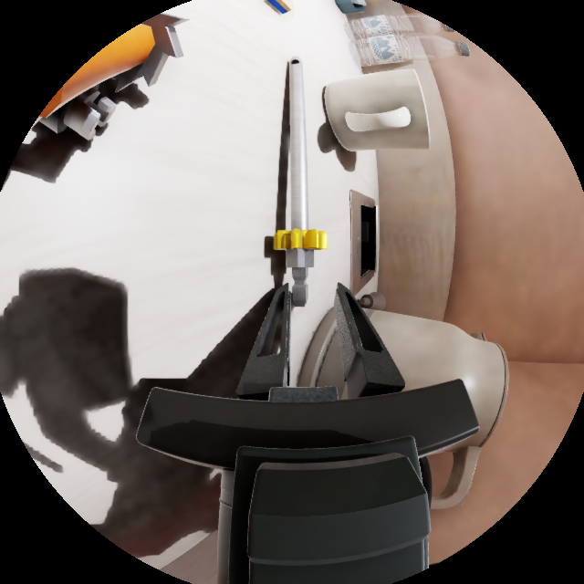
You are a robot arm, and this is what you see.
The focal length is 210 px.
Operator: Check whether the white mug at [364, 99] lies right of the TCP. True or false?
Robot: true
Operator: If the end effector travels 10 cm straight along where it's pointed, does it stop short of the surface at [510, 220]? True or false?
Robot: true
Operator: Determine whether the surface at [510, 220] is positioned to the right of the gripper in the frame. True or false?
Robot: true
